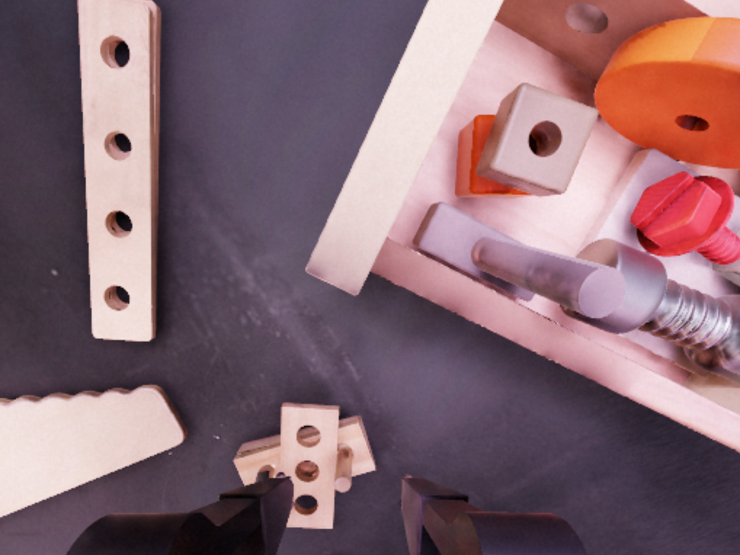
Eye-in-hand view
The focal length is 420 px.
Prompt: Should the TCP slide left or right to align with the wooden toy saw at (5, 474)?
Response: Left

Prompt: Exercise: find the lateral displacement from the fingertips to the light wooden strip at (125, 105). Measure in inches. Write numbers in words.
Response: Left by four inches

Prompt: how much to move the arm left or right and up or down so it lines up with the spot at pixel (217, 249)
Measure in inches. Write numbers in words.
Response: Left by three inches, up by four inches

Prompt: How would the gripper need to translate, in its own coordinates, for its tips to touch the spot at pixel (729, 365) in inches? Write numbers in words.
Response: Right by six inches, up by two inches, forward by one inch

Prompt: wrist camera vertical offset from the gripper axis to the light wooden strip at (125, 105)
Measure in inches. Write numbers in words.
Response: Up by six inches

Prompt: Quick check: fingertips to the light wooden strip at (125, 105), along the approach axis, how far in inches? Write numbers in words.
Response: One inch

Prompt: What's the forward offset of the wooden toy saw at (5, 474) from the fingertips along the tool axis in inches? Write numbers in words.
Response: Three inches

